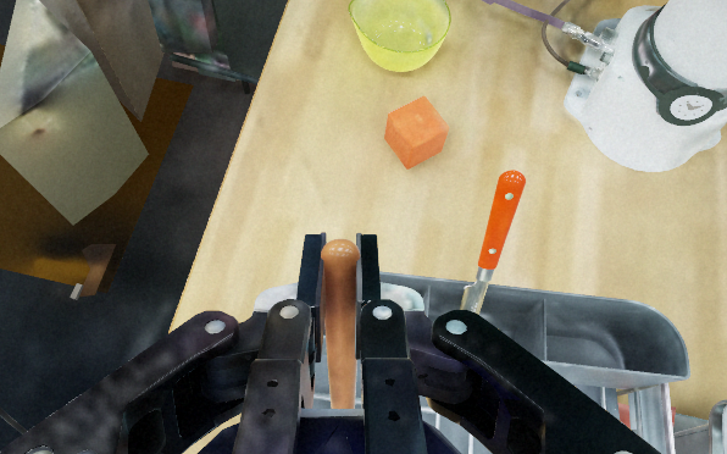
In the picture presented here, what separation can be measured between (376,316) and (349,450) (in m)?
0.040

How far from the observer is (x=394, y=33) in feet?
2.445

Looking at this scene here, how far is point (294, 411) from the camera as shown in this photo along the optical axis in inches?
4.48

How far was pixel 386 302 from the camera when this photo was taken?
0.151 m

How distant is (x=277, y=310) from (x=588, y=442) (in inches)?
3.06

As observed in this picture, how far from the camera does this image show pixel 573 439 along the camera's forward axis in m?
0.114

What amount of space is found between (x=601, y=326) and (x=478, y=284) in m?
0.135

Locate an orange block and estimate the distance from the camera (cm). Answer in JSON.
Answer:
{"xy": [412, 127], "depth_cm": 62.9}

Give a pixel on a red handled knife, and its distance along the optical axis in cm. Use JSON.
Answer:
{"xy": [516, 182], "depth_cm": 37.9}

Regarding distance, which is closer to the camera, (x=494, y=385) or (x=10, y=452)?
(x=10, y=452)

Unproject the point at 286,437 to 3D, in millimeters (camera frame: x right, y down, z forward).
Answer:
(-15, 40, 108)

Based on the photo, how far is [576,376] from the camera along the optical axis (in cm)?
46.9

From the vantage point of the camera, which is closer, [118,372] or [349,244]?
[118,372]

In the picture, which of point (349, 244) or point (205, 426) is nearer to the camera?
point (205, 426)

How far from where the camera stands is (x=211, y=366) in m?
0.142

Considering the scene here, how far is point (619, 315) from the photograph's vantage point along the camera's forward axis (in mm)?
473

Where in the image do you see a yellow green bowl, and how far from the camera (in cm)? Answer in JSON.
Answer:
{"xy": [398, 37], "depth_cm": 74.3}

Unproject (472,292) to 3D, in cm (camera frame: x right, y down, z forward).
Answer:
(8.6, 5.2, 45.3)

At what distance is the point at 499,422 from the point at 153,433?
0.270 ft

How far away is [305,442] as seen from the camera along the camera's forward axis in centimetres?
11.5
